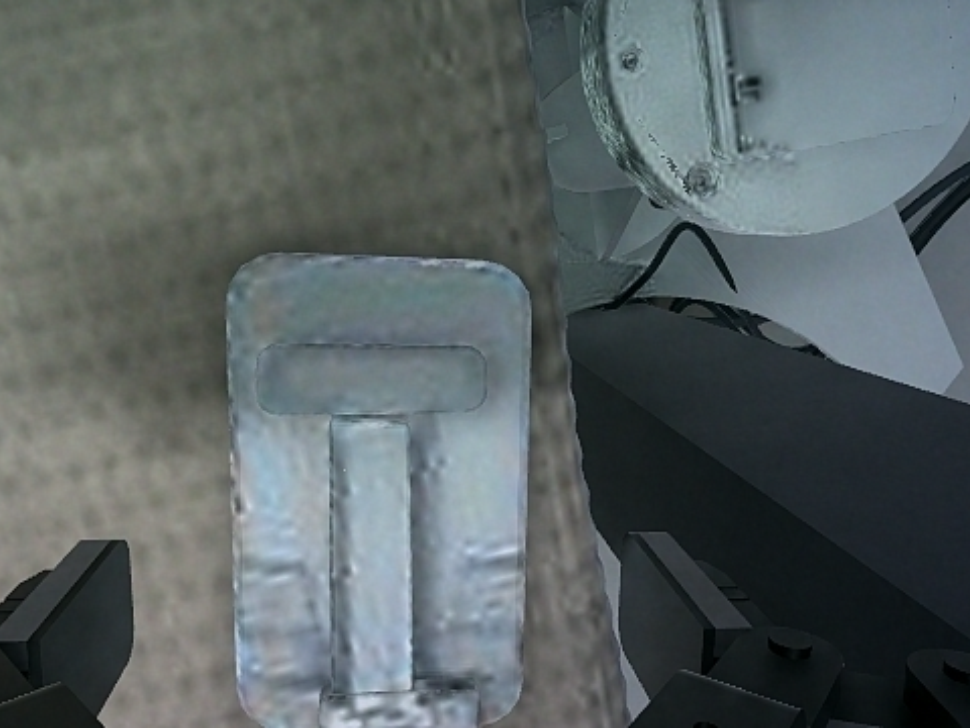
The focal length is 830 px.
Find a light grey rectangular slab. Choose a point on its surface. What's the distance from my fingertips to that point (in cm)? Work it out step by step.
Where the fingertips would meet: pixel (379, 573), depth ~ 15.1 cm
Light grey rectangular slab: pixel (409, 435), depth ~ 18.0 cm
Ahead = object depth - fingertip depth = 18.0 - 15.1 = 2.9 cm
Right of the fingertips ~ 0.5 cm
Down from the fingertips ~ -2.2 cm
Distance = sqrt(ahead**2 + right**2 + down**2) = sqrt(2.9**2 + 0.5**2 + (-2.2)**2) = 3.7 cm
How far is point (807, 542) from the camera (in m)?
0.309
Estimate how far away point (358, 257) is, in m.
0.179
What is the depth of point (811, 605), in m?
0.313
